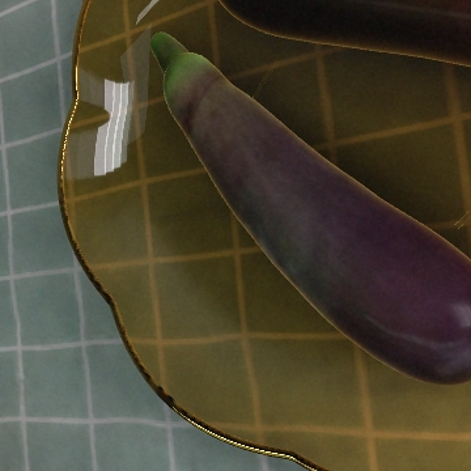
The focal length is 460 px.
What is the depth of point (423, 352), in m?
0.129
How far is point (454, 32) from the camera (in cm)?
14.5
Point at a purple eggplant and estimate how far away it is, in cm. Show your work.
Pixel: (308, 236)
Edge pixels: (274, 265), (344, 172)
Size in the image = √((344 - 274)² + (265 - 172)²) = 116 px
Real size ≈ 3.9 cm
Distance from the camera = focal length × real size / size in the image = 460 × 3.9 / 116 = 15.5 cm
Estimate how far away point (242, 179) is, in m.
0.161
